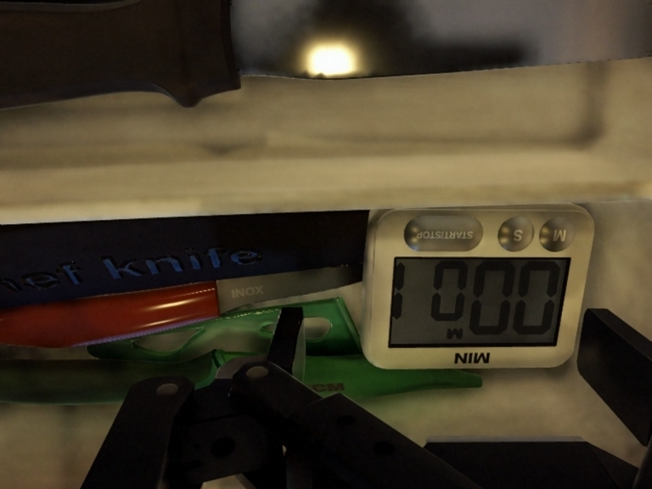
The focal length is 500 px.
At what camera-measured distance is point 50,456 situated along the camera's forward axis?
0.567 feet

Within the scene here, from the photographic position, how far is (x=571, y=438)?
9.6 cm

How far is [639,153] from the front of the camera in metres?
0.16

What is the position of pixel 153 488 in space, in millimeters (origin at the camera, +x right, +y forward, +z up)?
(-27, 79, -38)

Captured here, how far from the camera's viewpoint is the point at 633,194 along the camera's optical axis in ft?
0.47

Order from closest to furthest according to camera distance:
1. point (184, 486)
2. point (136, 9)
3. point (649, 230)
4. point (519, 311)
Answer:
point (184, 486), point (136, 9), point (649, 230), point (519, 311)

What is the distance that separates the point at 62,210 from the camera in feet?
0.43

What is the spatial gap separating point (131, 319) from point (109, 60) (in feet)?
0.29

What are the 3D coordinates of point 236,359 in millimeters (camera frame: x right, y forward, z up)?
(-23, 128, -29)

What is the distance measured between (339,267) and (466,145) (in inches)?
2.50

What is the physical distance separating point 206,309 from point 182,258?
23 millimetres

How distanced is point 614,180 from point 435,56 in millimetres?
63

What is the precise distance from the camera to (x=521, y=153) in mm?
176

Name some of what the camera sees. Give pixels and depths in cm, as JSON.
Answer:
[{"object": "red handled paring knife", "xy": [62, 317], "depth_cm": 17.8}]

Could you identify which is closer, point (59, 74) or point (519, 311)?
point (59, 74)

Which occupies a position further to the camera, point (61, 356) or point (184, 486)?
point (61, 356)

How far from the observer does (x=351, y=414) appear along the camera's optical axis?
0.09 meters

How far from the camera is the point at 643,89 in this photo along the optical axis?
15.6 centimetres
